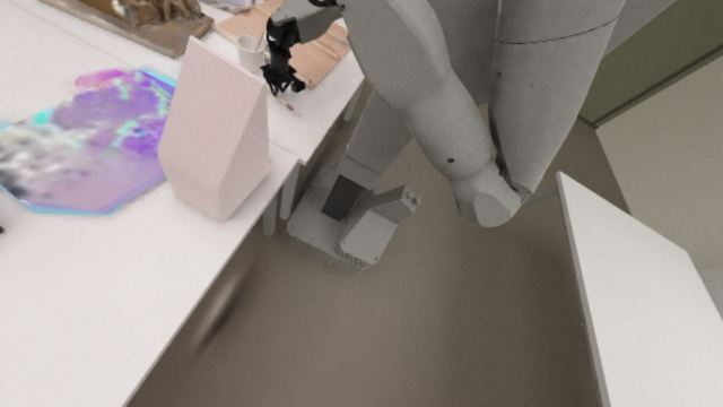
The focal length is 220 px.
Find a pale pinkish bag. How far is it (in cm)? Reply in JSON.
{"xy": [200, 141], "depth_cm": 45.5}
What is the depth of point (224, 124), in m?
0.444
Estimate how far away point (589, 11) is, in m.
0.214
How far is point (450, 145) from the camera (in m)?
0.336
